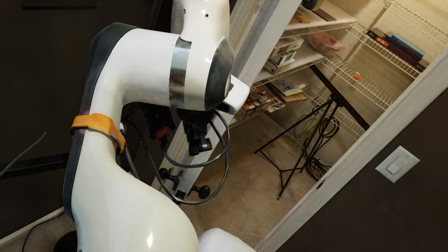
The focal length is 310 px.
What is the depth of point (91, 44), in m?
0.388
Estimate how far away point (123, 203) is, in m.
0.277
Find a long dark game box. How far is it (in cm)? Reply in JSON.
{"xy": [378, 37], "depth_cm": 215.5}
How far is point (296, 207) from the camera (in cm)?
136.0
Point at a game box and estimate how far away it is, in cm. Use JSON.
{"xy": [274, 70], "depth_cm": 166.9}
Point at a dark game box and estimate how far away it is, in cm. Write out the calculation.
Location: (392, 41)
Opposite edges: (384, 33), (421, 58)
Size in the image = sqrt((421 - 384)^2 + (58 - 33)^2) = 45 px
Physical size: about 28.7 cm
Depth = focal length * physical size / size in the image = 310 * 28.7 / 45 = 197.7 cm
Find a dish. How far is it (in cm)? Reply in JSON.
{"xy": [318, 41], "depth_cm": 228.7}
